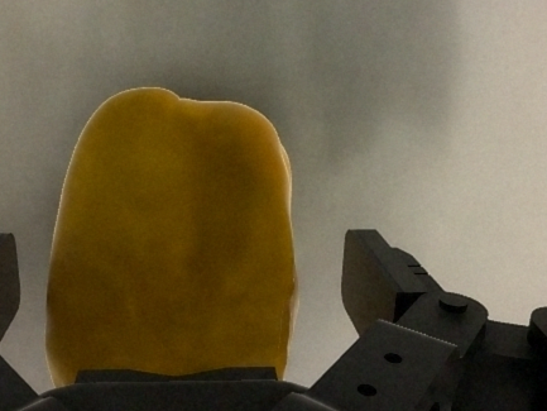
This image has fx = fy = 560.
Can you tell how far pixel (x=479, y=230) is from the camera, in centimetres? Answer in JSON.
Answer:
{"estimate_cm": 21}
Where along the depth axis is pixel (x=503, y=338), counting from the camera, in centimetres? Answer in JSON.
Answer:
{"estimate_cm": 11}
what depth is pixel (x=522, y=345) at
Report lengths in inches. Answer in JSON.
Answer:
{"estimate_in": 4}
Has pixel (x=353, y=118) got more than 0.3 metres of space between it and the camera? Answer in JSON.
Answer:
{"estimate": false}
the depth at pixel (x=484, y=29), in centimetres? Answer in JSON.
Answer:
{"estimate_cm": 19}
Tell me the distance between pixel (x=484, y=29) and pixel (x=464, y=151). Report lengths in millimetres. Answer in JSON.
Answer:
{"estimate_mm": 40}
